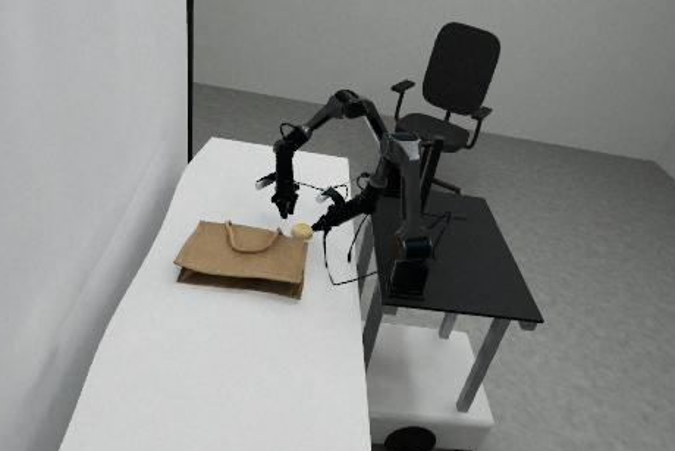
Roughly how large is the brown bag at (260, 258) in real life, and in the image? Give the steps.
Actual size ~ 36.5 cm
Edges: (180, 248), (304, 265)
Size in the image = sqrt((304 - 180)**2 + (265 - 248)**2) = 125 px
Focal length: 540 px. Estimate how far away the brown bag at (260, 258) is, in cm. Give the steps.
Depth = focal length * actual size / size in the image = 540 * 36.5 / 125 = 157.7 cm
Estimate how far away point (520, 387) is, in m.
2.564
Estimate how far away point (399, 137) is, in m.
1.438
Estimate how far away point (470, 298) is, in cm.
158.0
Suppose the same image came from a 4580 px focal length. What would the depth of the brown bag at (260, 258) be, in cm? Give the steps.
Depth = focal length * actual size / size in the image = 4580 * 36.5 / 125 = 1337.4 cm
